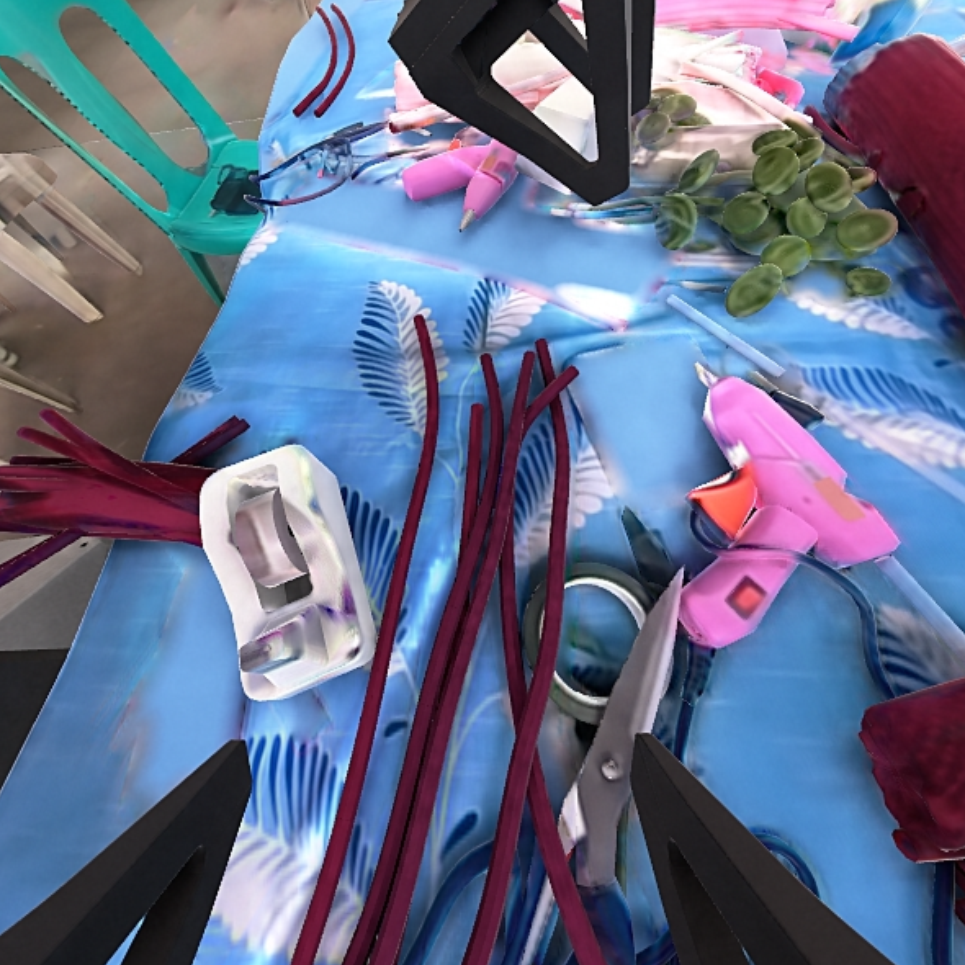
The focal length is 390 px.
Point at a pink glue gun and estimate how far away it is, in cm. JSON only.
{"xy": [774, 442], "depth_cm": 18.6}
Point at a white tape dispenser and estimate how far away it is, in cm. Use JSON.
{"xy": [298, 514], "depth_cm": 17.0}
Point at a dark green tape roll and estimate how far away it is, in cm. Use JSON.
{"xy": [592, 576], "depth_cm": 17.6}
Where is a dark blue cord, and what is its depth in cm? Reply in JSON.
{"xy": [872, 658], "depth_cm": 16.0}
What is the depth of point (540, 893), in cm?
13.2
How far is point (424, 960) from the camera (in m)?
0.13
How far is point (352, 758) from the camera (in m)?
0.16
